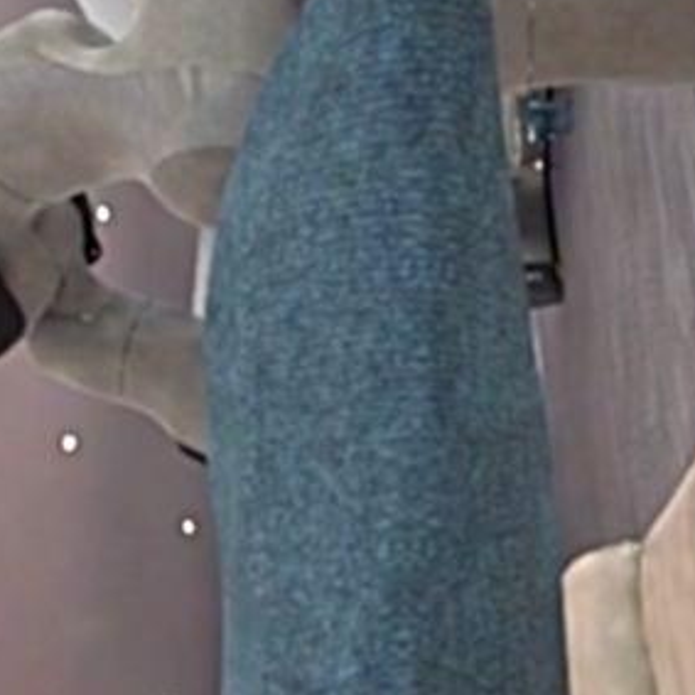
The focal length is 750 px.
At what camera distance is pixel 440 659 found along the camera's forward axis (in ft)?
0.450

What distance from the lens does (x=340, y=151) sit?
159mm

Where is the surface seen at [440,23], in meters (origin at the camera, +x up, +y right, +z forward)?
(0.059, 0.019, 0.155)

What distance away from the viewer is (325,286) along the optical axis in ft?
0.515

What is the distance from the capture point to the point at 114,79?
49.7 centimetres

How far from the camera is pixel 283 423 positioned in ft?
0.517

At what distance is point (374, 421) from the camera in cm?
14.9

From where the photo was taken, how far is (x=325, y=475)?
0.151m

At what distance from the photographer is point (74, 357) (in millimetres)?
742

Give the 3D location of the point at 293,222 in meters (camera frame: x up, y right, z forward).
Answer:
(0.024, -0.010, 0.163)

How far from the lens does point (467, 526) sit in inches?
5.89

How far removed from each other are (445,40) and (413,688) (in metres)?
0.124

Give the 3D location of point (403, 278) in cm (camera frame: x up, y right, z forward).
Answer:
(1.2, 1.2, 15.3)
